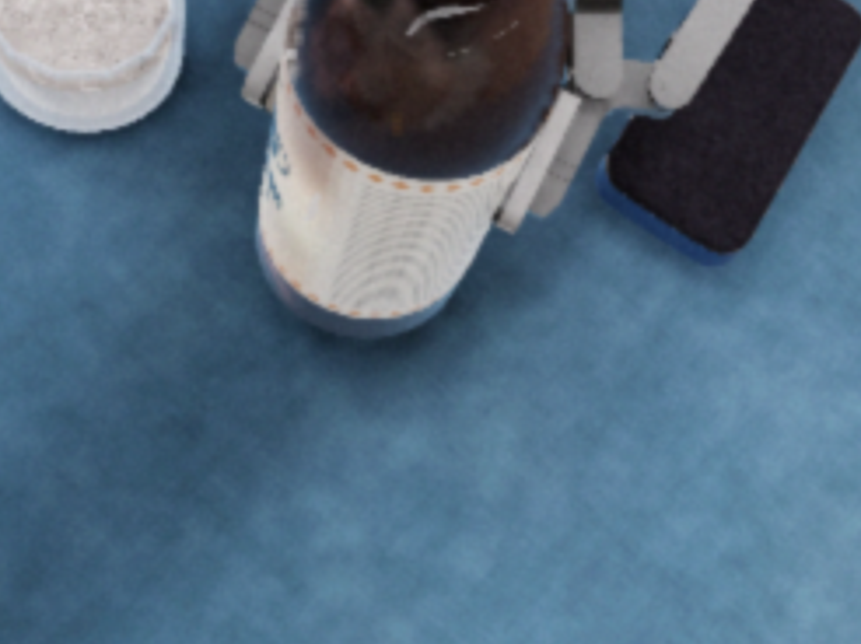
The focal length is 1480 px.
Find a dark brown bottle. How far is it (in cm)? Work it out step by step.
Position in the image: (456, 110)
Opposite edges: (276, 81), (545, 125)
Apparent span = √((545 - 276)² + (125 - 81)²) = 273 px
Actual span ≈ 6.3 cm
Depth = focal length × actual span / apparent span = 1480 × 6.3 / 273 = 34.2 cm
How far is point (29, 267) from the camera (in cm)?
43.2
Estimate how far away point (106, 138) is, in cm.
45.2
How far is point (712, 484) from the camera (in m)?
0.470
